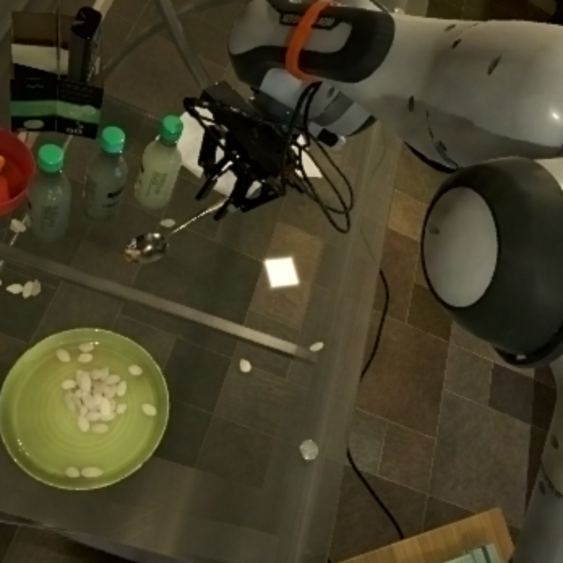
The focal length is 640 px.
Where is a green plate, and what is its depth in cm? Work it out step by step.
Position in the image: (25, 434)
Edge pixels: (83, 328), (83, 489)
Apparent size = 489 - 328 = 161 px
True size ≈ 18.7 cm
Depth = focal length × true size / apparent size = 640 × 18.7 / 161 = 74.3 cm
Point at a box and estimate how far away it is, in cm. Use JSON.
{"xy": [51, 94], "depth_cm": 82.0}
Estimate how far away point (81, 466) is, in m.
0.720
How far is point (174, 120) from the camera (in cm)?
76.8
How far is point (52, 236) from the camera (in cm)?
80.4
